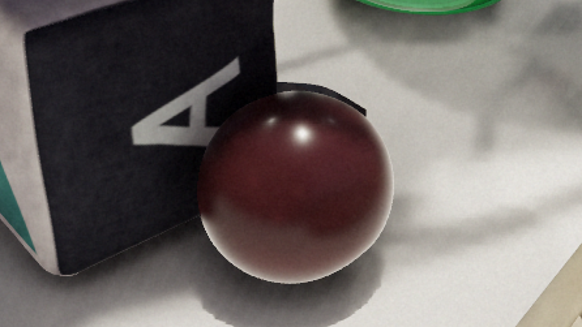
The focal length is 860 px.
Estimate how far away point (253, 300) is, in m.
0.237
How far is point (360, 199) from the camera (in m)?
0.224
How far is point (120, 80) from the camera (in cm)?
22.0
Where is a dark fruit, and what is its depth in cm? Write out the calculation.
Position in the image: (274, 179)
Edge pixels: (206, 230), (383, 142)
Apparent span = sqrt((383 - 206)**2 + (230 - 142)**2) = 198 px
Real span ~ 5.3 cm
Depth = focal length * real span / apparent span = 860 * 5.3 / 198 = 23.0 cm
